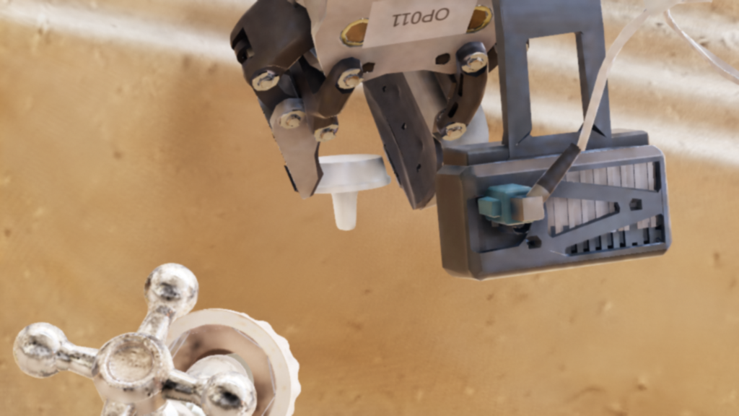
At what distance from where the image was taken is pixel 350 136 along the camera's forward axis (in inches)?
38.54

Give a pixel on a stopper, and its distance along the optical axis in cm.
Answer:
[354, 175], 85.1 cm

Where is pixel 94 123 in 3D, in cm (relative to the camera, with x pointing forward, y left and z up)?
(100.5, 11.0, 3.4)

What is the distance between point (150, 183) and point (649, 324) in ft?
0.689

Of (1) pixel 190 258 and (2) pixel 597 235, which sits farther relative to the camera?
(1) pixel 190 258

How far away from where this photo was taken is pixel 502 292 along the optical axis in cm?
101.5

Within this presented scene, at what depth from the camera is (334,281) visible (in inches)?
40.62

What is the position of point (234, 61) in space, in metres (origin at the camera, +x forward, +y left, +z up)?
(0.974, 0.052, 0.057)

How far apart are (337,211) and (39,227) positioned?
21.7 centimetres

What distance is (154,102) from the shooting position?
39.00 inches

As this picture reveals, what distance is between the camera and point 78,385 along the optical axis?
3.499ft

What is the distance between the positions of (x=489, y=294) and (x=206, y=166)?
0.413 ft

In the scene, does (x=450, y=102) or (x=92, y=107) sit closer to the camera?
(x=450, y=102)

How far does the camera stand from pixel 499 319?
1024 mm

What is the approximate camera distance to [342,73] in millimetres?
784

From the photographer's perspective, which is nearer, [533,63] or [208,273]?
[533,63]

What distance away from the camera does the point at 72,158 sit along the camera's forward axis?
1.020 m

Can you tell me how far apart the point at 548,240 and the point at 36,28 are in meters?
0.325
